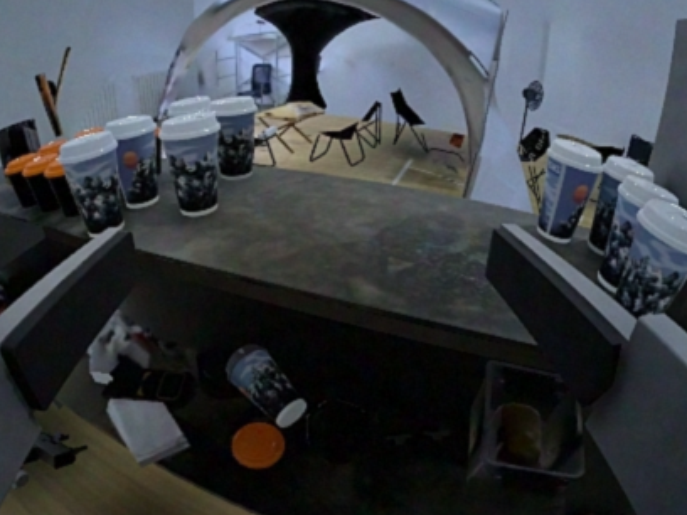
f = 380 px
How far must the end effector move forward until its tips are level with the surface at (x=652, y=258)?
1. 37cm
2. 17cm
2. 17cm
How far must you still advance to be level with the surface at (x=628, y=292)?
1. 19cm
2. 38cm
1. 19cm
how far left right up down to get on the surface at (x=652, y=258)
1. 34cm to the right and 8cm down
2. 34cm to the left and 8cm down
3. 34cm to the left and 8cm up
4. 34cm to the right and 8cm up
1. 34cm to the right and 8cm down
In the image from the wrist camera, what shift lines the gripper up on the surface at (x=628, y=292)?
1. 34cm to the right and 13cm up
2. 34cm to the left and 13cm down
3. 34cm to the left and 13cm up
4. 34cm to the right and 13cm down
4. 34cm to the right and 13cm down
